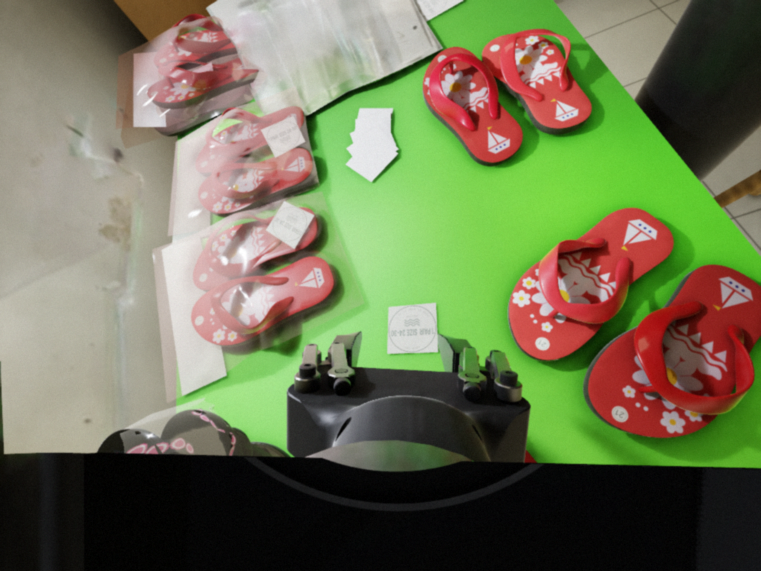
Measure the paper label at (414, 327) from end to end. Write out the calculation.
Real span ≈ 4.9 cm
Endpoints: (387, 329), (436, 327)
Span in the image = sqrt((436 - 387)^2 + (329 - 327)^2) = 49 px
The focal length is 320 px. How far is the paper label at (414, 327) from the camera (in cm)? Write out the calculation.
Distance from the camera = focal length * real span / span in the image = 320 * 4.9 / 49 = 32.0 cm
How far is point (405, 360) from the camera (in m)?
0.314
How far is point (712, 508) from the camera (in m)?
0.014
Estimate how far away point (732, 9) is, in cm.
27.3
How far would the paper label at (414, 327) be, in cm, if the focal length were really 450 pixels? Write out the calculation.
Distance from the camera = focal length * real span / span in the image = 450 * 4.9 / 49 = 45.0 cm
